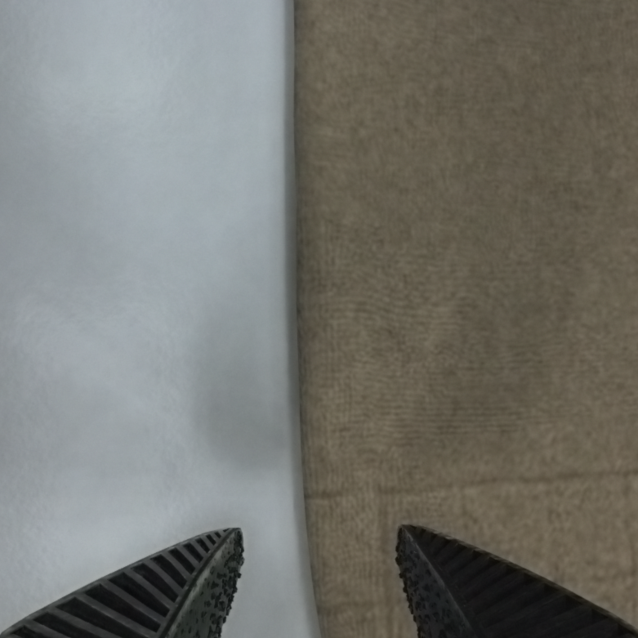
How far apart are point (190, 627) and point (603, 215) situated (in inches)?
6.32

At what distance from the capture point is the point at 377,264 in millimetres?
128

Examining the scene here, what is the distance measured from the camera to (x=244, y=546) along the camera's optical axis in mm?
136

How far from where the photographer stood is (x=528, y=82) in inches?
5.10

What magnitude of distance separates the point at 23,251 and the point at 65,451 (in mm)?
60

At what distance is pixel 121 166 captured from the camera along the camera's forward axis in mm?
120

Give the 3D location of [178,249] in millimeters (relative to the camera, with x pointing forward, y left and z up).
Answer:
(124, 43, 22)

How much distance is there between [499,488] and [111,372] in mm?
128

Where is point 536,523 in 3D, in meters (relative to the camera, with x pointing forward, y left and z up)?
(0.143, -0.071, -0.066)

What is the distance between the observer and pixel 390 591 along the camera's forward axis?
0.137m

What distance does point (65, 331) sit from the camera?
12.3 cm

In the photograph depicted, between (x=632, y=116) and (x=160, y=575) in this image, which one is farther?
(x=632, y=116)

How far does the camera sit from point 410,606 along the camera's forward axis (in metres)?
0.102

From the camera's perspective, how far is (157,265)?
4.88 inches

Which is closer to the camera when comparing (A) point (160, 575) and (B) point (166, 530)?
(A) point (160, 575)

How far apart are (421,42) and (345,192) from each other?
0.178 feet

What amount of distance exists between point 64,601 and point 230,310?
0.075m

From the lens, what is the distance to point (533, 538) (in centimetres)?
14.3

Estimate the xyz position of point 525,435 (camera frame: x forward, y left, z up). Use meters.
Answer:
(0.140, -0.068, -0.037)

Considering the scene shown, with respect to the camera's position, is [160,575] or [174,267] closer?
[160,575]

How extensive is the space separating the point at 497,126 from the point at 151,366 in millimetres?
134
